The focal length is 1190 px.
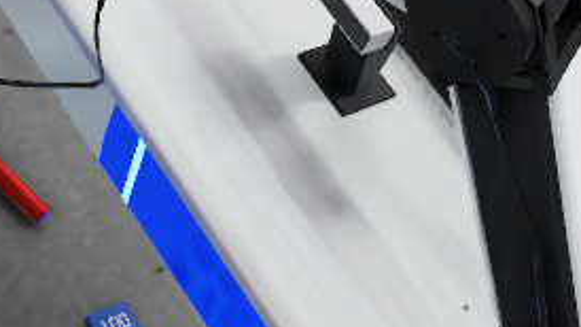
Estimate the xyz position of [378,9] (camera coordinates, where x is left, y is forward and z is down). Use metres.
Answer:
(-0.063, 0.861, -0.110)

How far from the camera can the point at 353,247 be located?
2.876 feet

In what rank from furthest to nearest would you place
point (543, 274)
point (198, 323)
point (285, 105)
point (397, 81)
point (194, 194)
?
point (397, 81) > point (285, 105) > point (194, 194) > point (198, 323) > point (543, 274)

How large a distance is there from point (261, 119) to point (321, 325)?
0.577 feet

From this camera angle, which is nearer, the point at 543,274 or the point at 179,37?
the point at 543,274

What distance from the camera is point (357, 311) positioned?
33.27 inches

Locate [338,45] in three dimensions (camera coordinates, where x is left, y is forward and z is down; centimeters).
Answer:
(-3.7, 93.9, -9.2)

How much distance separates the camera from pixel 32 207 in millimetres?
784

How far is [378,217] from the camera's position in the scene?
90.2cm

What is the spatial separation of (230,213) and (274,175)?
5.4cm

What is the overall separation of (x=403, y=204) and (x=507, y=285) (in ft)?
0.857

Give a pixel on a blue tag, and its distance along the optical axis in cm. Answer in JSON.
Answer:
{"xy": [109, 323], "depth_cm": 76.3}

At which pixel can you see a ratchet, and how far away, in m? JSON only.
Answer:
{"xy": [22, 187], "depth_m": 0.788}

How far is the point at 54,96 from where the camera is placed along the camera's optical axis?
33.81 inches

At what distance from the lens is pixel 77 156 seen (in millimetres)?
837

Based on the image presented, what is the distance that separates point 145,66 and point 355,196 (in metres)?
0.187

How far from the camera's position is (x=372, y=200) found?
2.982ft

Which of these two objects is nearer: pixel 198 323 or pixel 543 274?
pixel 543 274

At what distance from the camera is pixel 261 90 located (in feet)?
3.059
